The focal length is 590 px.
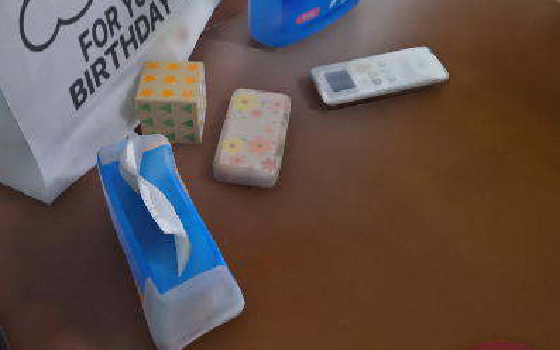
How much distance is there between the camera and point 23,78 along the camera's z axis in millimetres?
404

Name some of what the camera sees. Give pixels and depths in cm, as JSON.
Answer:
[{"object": "white remote control", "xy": [377, 78], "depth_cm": 59.3}, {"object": "beige patterned case", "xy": [240, 151], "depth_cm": 51.8}, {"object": "patterned cube", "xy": [172, 109], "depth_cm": 51.5}, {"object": "blue tissue pack", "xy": [137, 184], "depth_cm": 38.1}]

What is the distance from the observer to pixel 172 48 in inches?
22.59

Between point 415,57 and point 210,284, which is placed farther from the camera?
point 415,57

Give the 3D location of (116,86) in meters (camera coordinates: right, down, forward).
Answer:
(-0.144, -0.078, 0.517)

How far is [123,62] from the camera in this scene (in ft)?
1.694

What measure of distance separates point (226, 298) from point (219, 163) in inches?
5.89

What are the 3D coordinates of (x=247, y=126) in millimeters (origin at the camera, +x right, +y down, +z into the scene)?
(-30, -44, 539)

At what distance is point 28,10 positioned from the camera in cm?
39.1

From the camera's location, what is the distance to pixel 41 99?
16.89 inches

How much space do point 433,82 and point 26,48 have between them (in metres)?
0.384

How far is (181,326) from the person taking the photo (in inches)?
15.10

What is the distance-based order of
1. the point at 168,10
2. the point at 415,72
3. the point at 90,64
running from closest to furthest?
the point at 90,64
the point at 168,10
the point at 415,72

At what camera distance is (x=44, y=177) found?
465 millimetres

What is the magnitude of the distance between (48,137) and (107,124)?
7.5 cm

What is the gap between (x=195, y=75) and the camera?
0.530 metres

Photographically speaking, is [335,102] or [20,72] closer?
[20,72]

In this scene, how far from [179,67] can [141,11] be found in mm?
58
